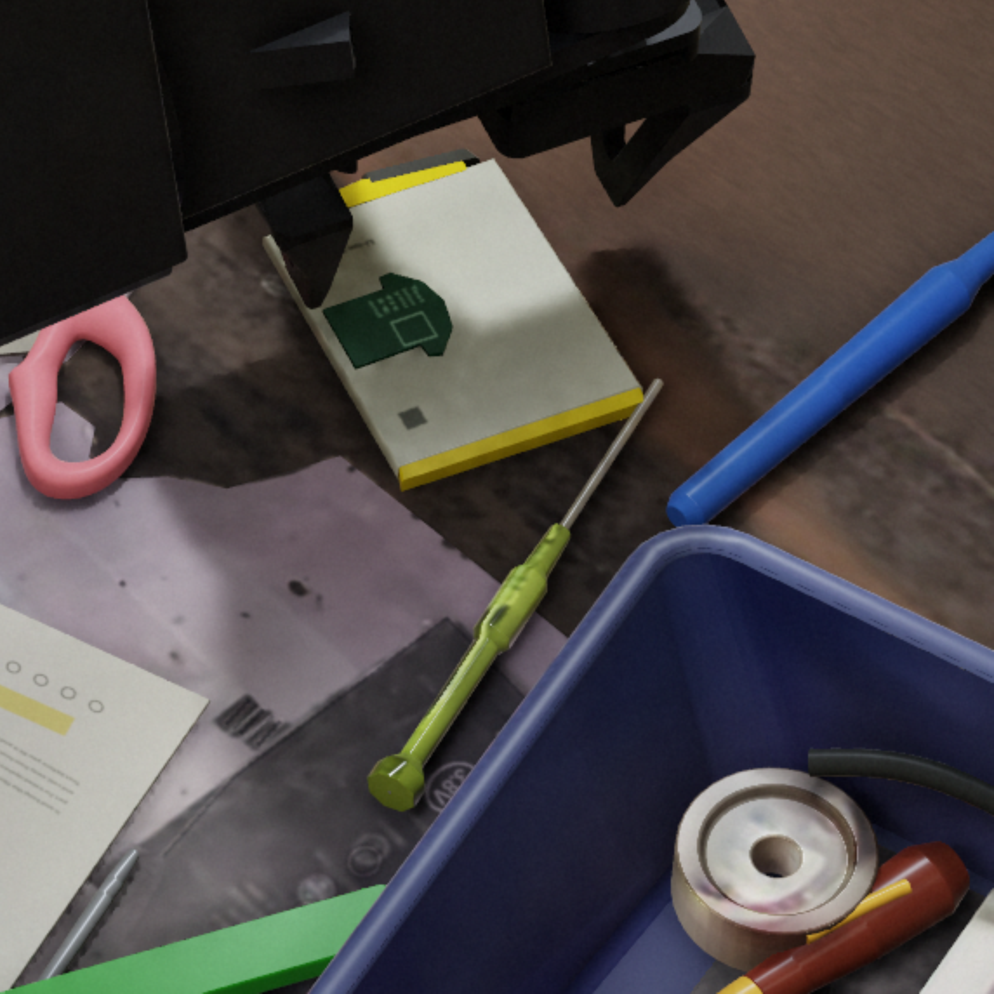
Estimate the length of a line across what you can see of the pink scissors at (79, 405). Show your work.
Actual size ≈ 4.1 cm
Opposite edges: (17, 432), (156, 374)
Size in the image = √((156 - 17)² + (432 - 374)²) = 151 px
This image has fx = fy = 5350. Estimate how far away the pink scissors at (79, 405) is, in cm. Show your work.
Distance = focal length · actual size / size in the image = 5350 · 4.1 / 151 = 145.3 cm
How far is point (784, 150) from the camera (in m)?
1.48
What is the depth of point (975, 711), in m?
1.29
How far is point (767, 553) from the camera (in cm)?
130.7
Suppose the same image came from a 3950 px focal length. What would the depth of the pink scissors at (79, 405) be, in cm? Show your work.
Distance = focal length · actual size / size in the image = 3950 · 4.1 / 151 = 107.3 cm
